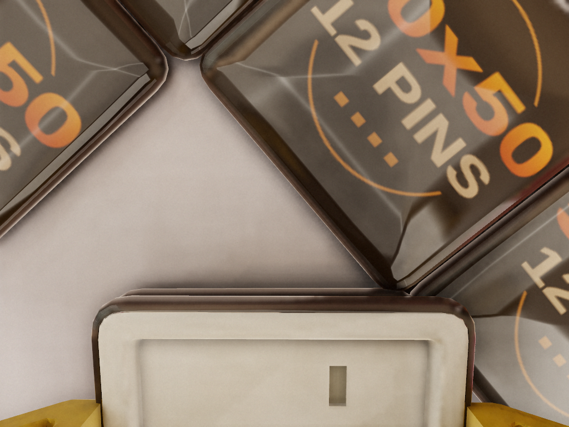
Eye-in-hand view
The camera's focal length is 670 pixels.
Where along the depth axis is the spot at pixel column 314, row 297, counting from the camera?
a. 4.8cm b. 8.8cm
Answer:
b
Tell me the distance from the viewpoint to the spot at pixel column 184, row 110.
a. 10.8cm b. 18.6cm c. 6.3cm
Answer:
a
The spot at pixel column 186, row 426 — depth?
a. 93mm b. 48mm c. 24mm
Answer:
a
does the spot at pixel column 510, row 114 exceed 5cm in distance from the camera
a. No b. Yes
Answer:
b
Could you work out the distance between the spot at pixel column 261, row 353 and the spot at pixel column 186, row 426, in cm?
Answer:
1.5cm.
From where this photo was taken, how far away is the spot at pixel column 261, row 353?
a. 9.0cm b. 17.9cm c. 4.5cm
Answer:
a
